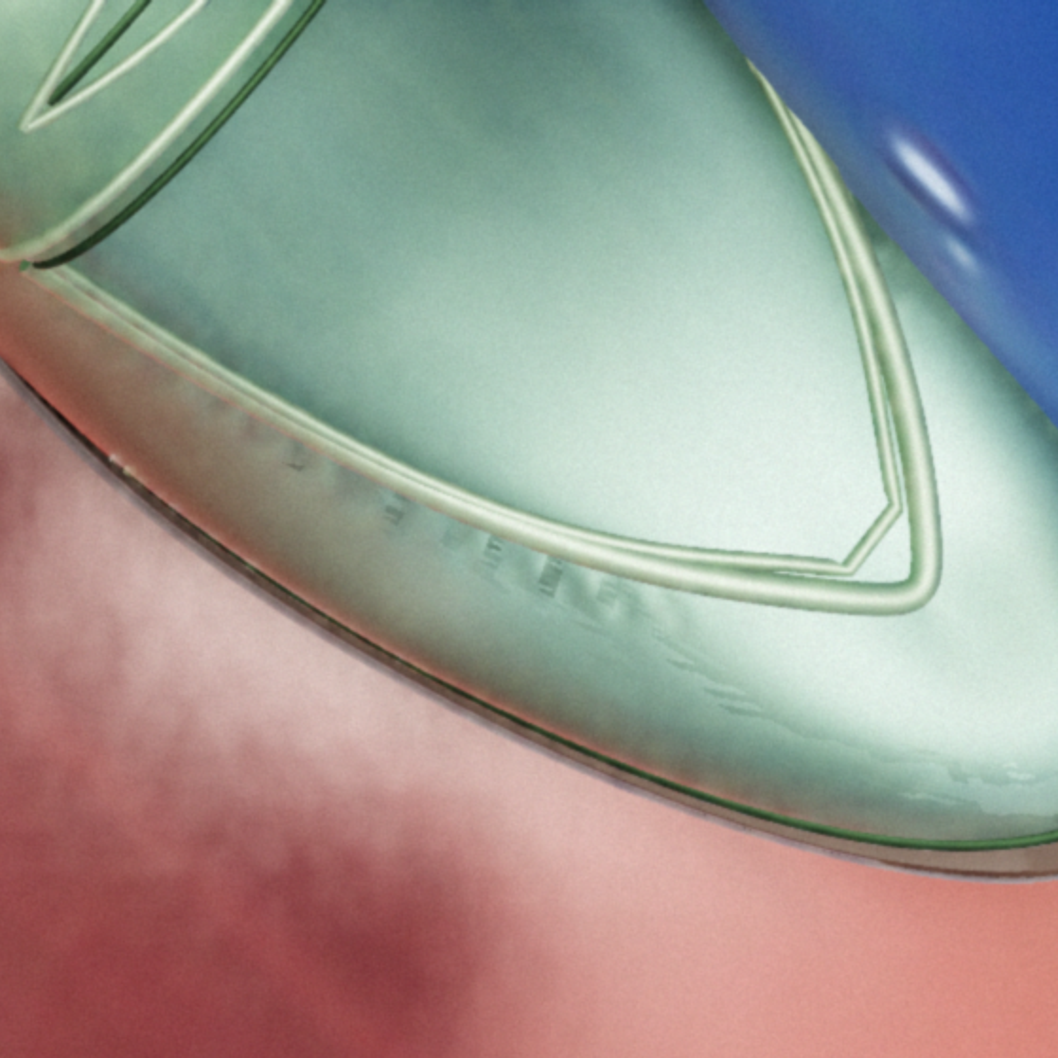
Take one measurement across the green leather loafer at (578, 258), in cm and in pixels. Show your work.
True span ~ 8.4 cm
Edges: (231, 580), (768, 82)
Span in pixels = sqrt((768 - 231)**2 + (580 - 82)**2) = 732 px
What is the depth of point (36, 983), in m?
0.280
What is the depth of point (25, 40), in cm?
20.4
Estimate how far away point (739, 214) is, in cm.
24.8
